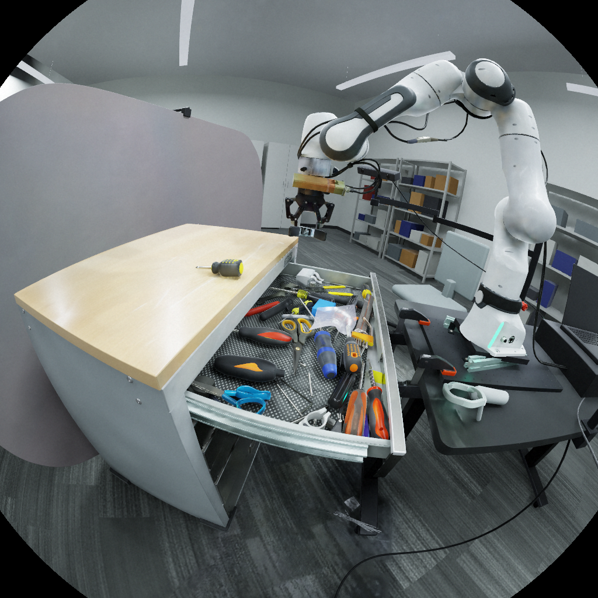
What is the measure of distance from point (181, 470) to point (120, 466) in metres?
0.427

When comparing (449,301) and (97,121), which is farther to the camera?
(449,301)

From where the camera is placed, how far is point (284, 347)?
498 millimetres

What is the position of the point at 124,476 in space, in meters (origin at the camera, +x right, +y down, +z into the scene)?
(-0.601, 0.609, 0.566)

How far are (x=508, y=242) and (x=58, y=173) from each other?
124.7 centimetres

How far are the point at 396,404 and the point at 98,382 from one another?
1.415 ft

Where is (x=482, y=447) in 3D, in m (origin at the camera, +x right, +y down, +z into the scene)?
(0.326, 0.264, 0.309)

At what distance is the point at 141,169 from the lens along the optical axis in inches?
30.46

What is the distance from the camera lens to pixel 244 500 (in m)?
0.751

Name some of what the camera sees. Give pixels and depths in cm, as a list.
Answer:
- blue handled scissors (250, 391): 36.9 cm
- drawer (216, 440): 39.3 cm

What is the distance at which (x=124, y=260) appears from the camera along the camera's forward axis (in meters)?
0.486

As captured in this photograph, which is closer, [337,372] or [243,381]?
[243,381]

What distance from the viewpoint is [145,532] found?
0.515m

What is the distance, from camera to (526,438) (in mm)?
302

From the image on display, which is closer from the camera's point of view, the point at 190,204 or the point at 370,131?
the point at 370,131

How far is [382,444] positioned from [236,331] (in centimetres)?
34.9

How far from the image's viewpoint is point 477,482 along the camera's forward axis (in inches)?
31.07

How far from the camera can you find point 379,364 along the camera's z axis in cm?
48.0
